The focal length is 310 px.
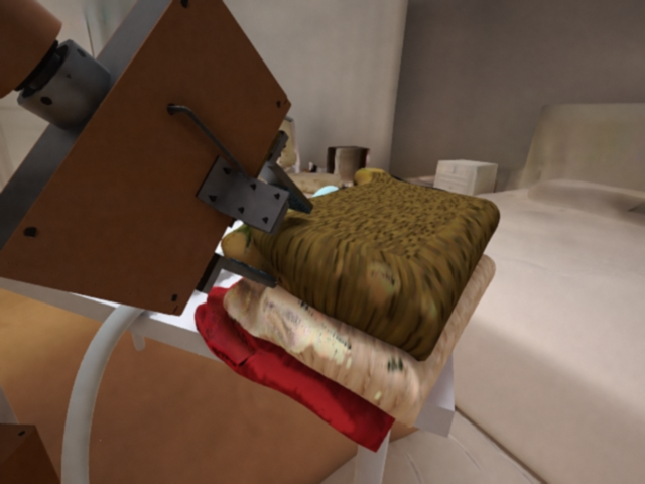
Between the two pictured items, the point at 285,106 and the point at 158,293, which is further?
the point at 285,106

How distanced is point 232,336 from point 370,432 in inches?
6.27

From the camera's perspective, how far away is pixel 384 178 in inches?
19.94

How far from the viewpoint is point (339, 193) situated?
15.87 inches

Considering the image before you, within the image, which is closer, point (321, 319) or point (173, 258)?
point (173, 258)

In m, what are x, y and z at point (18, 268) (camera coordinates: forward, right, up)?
(0.118, -0.116, -0.010)

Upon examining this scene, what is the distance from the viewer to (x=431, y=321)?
19.0 cm

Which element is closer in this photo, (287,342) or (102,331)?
(287,342)

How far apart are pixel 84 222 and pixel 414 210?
11.39 inches

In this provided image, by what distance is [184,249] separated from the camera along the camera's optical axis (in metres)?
0.17

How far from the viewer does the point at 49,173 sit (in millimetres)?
122

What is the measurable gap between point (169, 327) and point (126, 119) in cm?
30.0

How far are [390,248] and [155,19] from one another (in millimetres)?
188

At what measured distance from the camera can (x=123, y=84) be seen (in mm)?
131

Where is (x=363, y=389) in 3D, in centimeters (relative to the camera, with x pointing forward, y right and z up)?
(21.5, 2.8, -10.3)

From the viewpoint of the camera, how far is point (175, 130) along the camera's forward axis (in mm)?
154

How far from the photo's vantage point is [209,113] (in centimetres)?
16.6

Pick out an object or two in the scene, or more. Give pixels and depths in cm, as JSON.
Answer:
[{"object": "beige knit sweater", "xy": [293, 331], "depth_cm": 24.0}, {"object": "olive brown sweater", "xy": [399, 235], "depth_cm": 25.9}, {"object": "long hose", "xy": [73, 467], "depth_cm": 33.9}]
